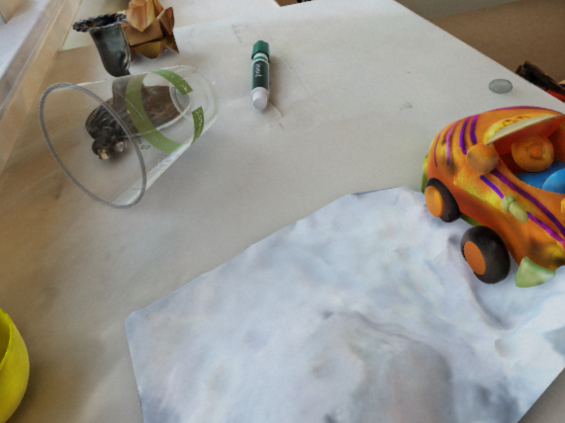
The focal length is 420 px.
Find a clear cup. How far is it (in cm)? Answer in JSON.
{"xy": [103, 159], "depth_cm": 31.8}
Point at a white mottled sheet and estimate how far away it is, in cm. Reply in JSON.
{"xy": [337, 410], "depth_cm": 14.7}
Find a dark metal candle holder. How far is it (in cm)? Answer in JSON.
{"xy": [107, 27], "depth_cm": 32.6}
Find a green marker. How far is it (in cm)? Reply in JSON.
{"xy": [259, 87], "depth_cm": 37.5}
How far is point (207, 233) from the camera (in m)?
0.266
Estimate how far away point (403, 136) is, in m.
0.324
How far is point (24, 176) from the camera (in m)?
0.336
